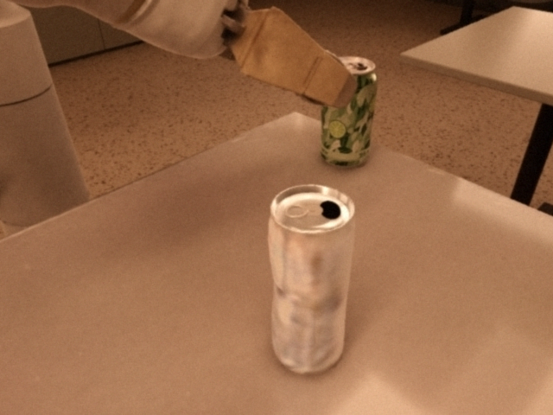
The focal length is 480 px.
(1) What's the difference between how far pixel <7, 212> is and how far pixel <305, 316> is from the camera, in cm?
Solution: 47.6 cm
(2) Camera-to-silver drink can seen at <303, 276> range, in cm?
Solution: 29.1 cm
(3) What depth would a depth sensor at the camera report for pixel <519, 405>, in cm?
Solution: 33.1 cm
(4) What's the z-distance of pixel <24, 110> from the camera, in cm?
Solution: 70.4 cm
(5) Could you check if pixel <369, 186> is closer to the camera than 36 cm?
Solution: no
(6) How far away does pixel <330, 252> sit from the point where this was shot, in cm?
Solution: 28.3 cm
(7) Tell me the distance from the camera to pixel <363, 399>. Use cm.
Solution: 33.5 cm
